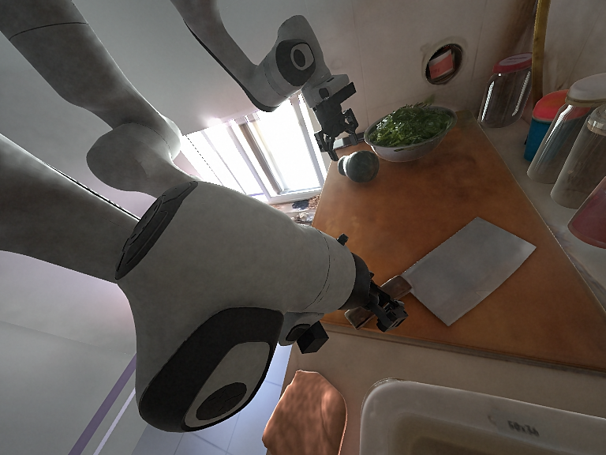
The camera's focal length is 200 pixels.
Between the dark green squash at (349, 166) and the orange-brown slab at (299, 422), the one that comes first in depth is the orange-brown slab.
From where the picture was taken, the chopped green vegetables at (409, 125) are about fifty-six centimetres away.
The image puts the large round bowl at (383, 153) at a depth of sixty centimetres.
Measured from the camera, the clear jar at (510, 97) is fifty-four centimetres away.
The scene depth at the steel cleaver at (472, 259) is thirty-five centimetres.
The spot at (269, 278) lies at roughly thirteen centimetres from the camera.
